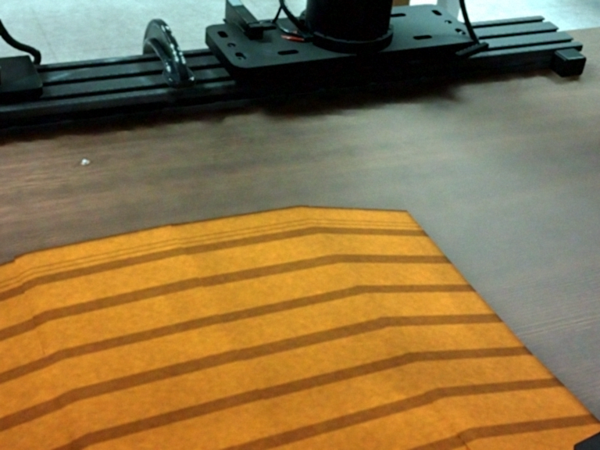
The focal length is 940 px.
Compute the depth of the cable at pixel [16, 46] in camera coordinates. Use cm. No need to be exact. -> 61cm
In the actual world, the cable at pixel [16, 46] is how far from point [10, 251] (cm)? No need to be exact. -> 17cm
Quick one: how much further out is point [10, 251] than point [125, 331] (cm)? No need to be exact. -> 7cm
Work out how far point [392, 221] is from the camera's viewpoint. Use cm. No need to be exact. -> 55cm
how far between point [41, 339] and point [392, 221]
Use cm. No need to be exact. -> 22cm
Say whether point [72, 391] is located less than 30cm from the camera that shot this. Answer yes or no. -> no
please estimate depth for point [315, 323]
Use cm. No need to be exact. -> 45cm
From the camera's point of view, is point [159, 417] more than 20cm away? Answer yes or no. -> yes
